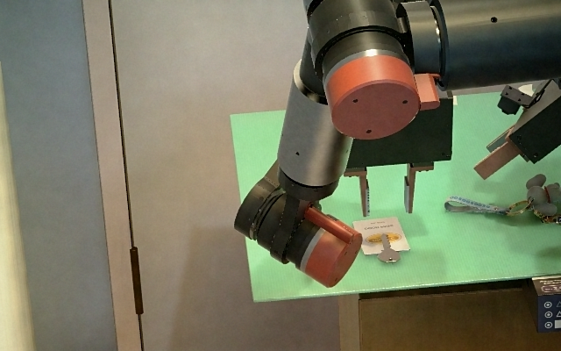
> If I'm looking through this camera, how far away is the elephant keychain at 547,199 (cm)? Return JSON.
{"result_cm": 228}
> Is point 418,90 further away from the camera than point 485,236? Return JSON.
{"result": false}
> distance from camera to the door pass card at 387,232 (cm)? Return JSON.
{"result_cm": 225}
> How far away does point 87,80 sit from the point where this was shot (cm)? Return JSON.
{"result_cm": 273}
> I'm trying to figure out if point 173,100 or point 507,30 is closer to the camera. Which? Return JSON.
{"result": "point 507,30"}
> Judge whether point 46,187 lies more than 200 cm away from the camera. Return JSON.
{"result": true}
